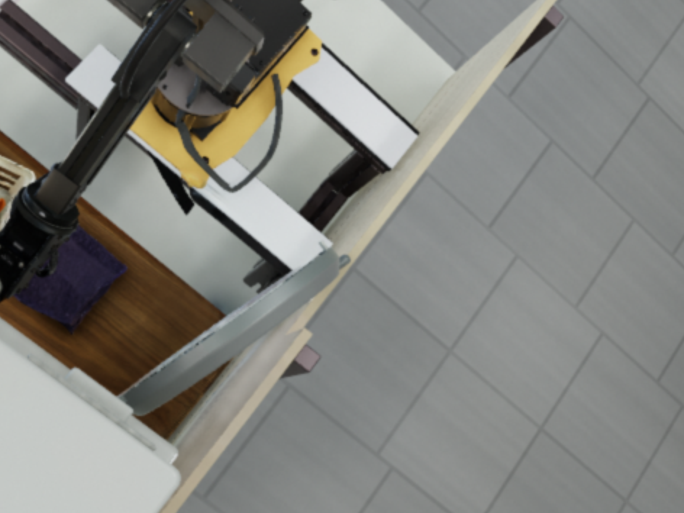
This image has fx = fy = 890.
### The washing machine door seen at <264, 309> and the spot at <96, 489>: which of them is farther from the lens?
The washing machine door seen at <264, 309> sits farther back.

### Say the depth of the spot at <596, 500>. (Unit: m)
The camera is 2.1 m from the spot at <596, 500>.

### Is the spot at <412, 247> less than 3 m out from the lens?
yes

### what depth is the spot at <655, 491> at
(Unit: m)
Approximately 2.2 m.

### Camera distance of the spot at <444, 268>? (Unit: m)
I'd estimate 2.1 m.

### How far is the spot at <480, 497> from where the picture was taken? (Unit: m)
The camera is 2.1 m from the spot at <480, 497>.

